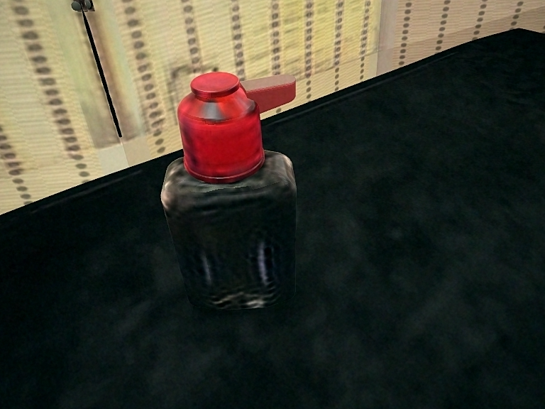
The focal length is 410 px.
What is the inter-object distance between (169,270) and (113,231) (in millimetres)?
47

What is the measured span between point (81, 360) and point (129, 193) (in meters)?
0.11

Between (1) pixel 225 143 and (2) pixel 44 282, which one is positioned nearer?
(1) pixel 225 143

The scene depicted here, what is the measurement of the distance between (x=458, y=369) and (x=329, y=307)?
5.6cm

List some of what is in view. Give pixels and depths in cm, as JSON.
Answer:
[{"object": "pump bottle", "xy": [248, 233], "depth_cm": 15.1}]

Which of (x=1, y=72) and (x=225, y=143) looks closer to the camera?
(x=225, y=143)

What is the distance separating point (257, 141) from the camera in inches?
5.47

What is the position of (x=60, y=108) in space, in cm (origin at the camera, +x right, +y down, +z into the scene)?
(-21.3, -9.6, 41.0)

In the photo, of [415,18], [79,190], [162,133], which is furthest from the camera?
[415,18]

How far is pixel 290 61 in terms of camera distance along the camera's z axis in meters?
0.58

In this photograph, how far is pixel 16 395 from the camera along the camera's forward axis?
15.9cm

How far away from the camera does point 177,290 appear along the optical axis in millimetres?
195

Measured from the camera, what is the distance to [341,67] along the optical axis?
26.63 inches

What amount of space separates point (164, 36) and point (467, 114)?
304 mm

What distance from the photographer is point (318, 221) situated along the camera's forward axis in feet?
0.75

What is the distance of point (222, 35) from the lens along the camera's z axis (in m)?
0.48

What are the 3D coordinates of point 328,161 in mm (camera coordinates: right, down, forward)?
(38, -29, 274)

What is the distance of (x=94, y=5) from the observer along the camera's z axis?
1.190 feet
